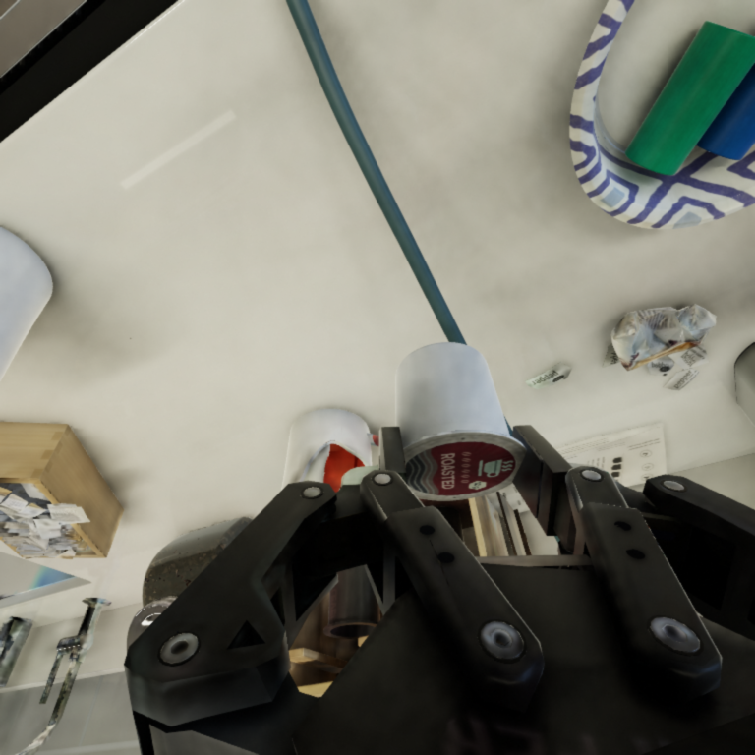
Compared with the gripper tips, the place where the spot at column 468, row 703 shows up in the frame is lower.
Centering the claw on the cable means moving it 55 mm to the left and 161 mm up.
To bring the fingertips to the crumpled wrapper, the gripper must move 186 mm to the right, 14 mm up and 180 mm forward.
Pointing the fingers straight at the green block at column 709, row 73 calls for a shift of 128 mm to the right and 151 mm up.
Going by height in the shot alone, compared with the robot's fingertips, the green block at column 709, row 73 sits higher.
